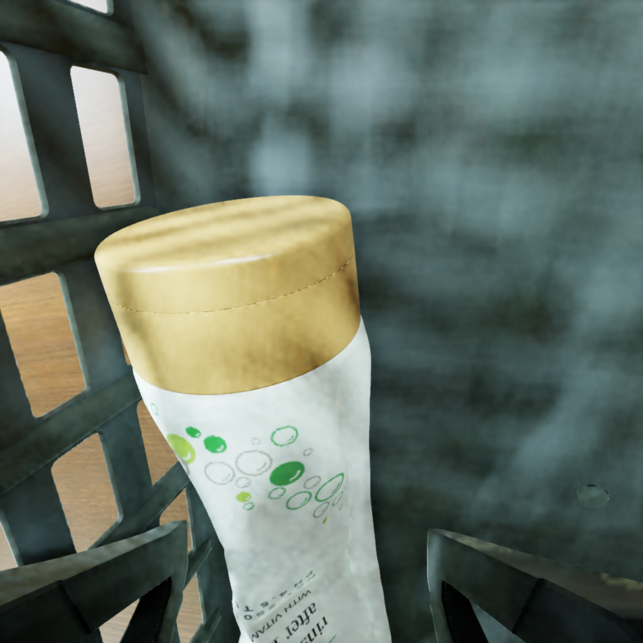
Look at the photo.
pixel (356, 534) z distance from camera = 0.120 metres
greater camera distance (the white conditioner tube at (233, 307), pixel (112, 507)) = pixel (112, 507)
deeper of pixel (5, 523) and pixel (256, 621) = pixel (256, 621)
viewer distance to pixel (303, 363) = 0.069 metres
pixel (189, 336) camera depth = 0.063 metres
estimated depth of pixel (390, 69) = 0.091 metres
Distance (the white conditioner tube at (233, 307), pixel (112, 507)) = 0.212 metres
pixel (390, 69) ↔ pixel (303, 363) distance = 0.068 metres
